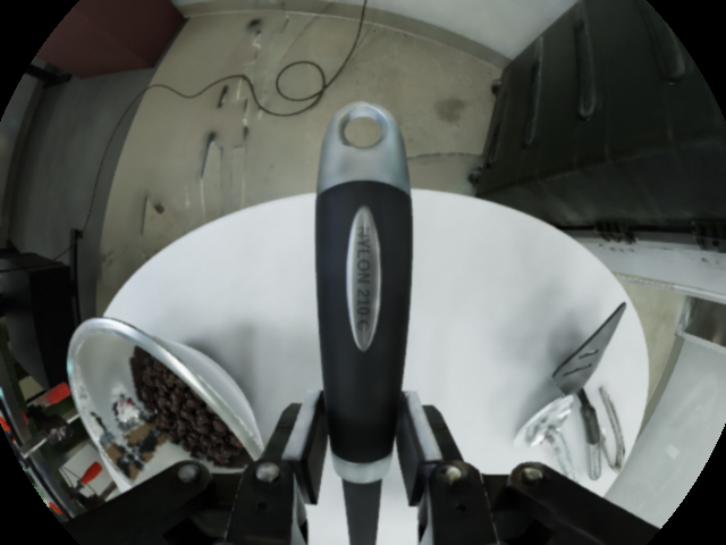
the spatula at (574,384) distance to camera (centimetres) = 17.8
the silver serving spoon at (531,435) distance to camera (centimetres) = 20.2
the black serving spoon at (373,196) distance to camera (centimetres) = 7.0
point (214,449) distance to camera (centimetres) = 18.3
point (610,245) distance to camera (centimetres) = 55.9
point (504,137) distance to camera (centimetres) = 66.6
farther of point (91,404) and point (626,148) = point (626,148)
